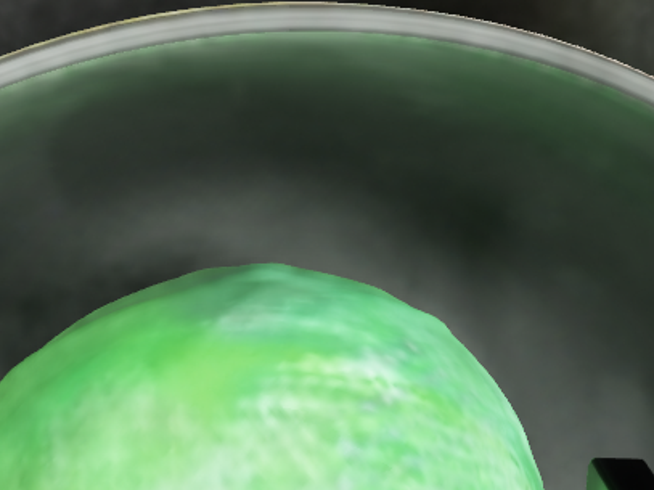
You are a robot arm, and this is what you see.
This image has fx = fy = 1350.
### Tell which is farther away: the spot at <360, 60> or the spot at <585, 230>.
the spot at <585, 230>

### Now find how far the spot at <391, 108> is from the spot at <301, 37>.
3.1cm

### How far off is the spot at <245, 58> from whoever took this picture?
15.3cm

